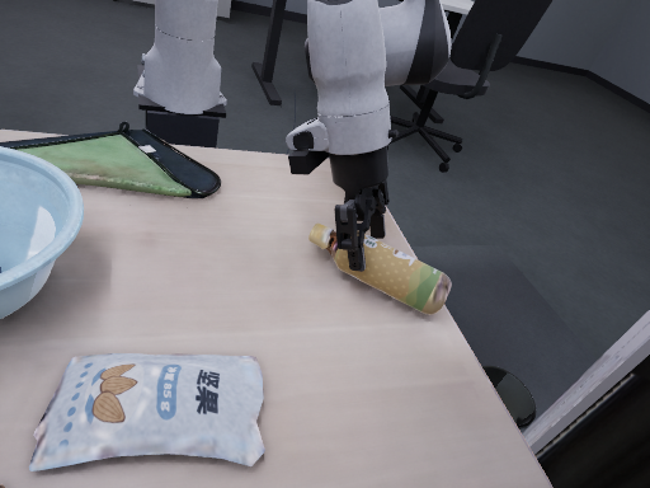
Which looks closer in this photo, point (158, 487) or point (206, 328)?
point (158, 487)

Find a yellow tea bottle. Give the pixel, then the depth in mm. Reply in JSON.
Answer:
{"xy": [405, 284], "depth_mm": 610}

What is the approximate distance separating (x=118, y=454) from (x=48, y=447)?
57 mm

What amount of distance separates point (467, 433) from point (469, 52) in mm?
2124

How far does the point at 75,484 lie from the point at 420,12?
0.601 m

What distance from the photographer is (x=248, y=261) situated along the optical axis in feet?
2.074

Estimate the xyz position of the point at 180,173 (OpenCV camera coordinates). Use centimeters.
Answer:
(-23.7, -11.6, 74.3)

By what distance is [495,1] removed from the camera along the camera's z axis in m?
2.031

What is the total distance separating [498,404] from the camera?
549 millimetres

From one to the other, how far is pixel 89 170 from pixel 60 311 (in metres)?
0.247

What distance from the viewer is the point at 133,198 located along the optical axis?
0.673 meters

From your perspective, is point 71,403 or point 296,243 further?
point 296,243

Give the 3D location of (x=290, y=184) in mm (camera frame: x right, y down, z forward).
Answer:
(-63, -106, 812)

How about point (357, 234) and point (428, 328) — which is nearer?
point (357, 234)

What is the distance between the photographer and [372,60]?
49.4 cm

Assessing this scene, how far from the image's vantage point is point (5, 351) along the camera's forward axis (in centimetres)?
44.6

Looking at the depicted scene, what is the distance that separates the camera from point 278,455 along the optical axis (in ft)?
1.427

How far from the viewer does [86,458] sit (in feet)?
1.253
